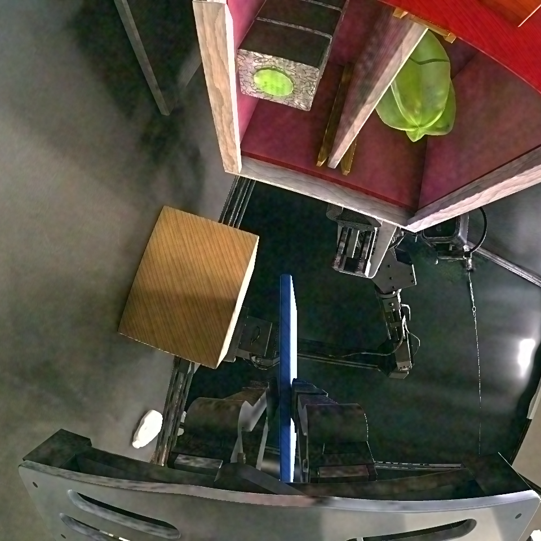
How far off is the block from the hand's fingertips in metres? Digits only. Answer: 0.141
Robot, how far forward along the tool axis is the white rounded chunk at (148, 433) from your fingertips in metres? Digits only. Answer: 0.207
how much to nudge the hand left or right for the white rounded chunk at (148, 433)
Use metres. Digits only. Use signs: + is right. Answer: -0.215
